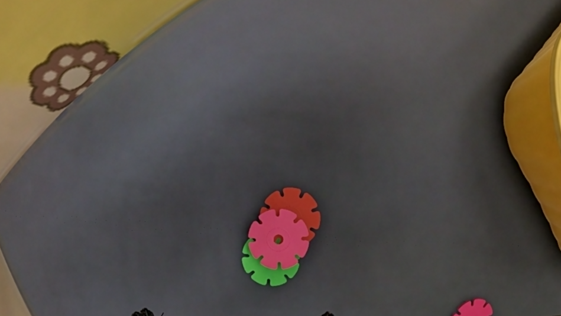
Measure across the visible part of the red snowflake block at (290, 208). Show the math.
Real size ≈ 3.2 cm
Edge pixels: (269, 195), (319, 225)
Size in pixels = sqrt((319 - 269)^2 + (225 - 195)^2) = 58 px
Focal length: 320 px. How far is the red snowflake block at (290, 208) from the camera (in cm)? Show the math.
Distance = focal length * real size / size in pixels = 320 * 3.2 / 58 = 17.7 cm
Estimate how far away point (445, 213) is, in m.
0.157
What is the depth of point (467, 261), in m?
0.155
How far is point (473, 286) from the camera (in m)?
0.155
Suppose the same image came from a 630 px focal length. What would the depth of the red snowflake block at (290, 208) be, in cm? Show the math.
Distance = focal length * real size / size in pixels = 630 * 3.2 / 58 = 34.8 cm
